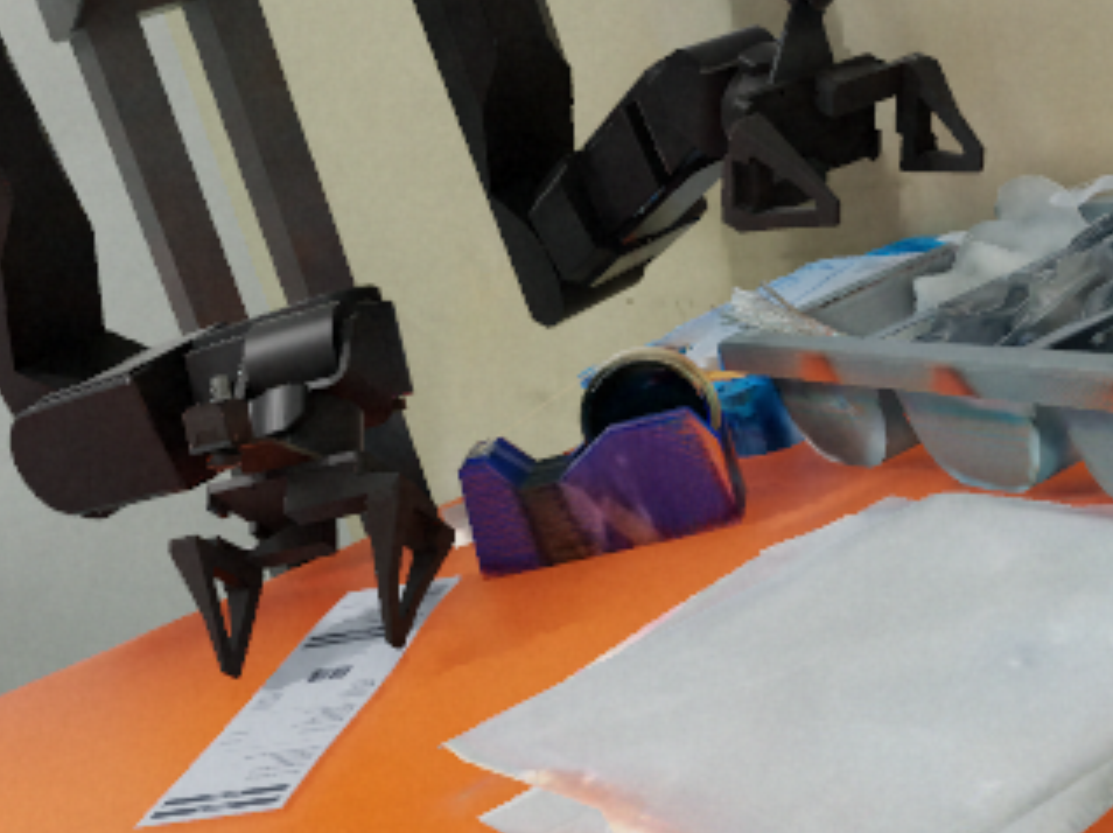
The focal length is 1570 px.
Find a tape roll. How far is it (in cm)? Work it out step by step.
Location: (614, 386)
Endpoints: (581, 398), (710, 384)
Span in the image = sqrt((710 - 581)^2 + (398 - 384)^2) = 130 px
Real span: about 7.4 cm
Distance from the camera = focal length * real span / span in the image = 1570 * 7.4 / 130 = 89.4 cm
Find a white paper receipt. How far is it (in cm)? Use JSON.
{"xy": [264, 761], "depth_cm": 77.7}
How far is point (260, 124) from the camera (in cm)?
122.9
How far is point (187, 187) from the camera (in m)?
1.212
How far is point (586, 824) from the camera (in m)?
0.603
